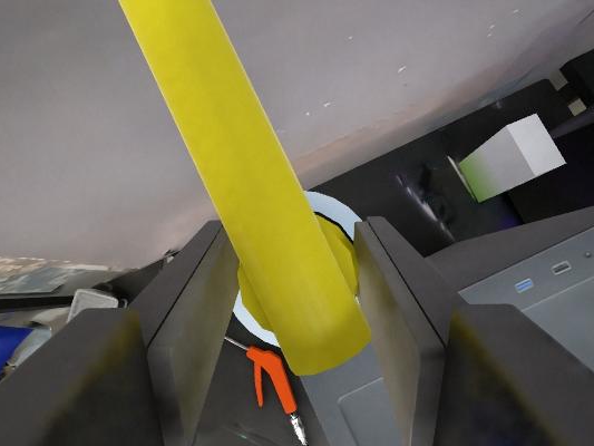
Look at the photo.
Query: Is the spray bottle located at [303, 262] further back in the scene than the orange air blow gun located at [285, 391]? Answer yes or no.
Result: no
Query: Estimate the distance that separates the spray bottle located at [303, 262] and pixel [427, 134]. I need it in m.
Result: Estimated: 0.820 m.
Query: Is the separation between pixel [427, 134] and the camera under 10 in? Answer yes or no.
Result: no
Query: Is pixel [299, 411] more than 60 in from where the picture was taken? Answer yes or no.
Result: no
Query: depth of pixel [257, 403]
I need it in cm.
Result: I'd estimate 69.8 cm.
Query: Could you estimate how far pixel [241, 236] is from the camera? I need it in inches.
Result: Maybe 1.9 in.
